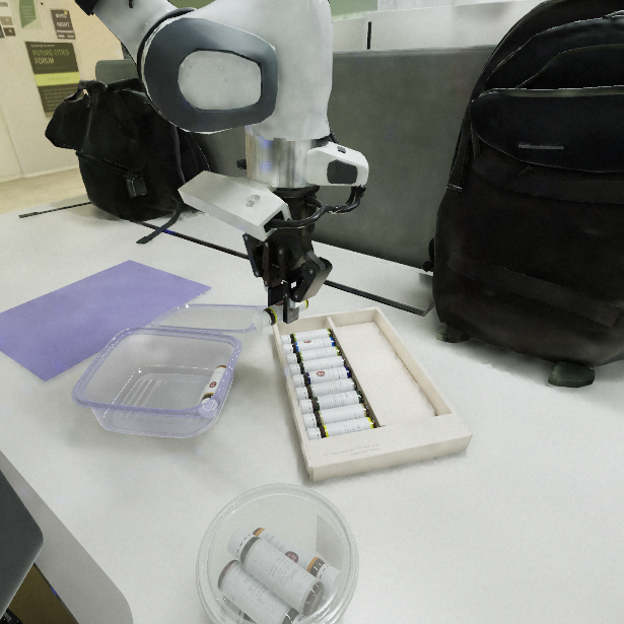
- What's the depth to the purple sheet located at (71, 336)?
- 0.696 meters
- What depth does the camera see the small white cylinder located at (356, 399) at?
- 0.535 meters
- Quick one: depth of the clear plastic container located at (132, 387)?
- 0.591 meters
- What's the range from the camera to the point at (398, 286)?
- 0.832 meters
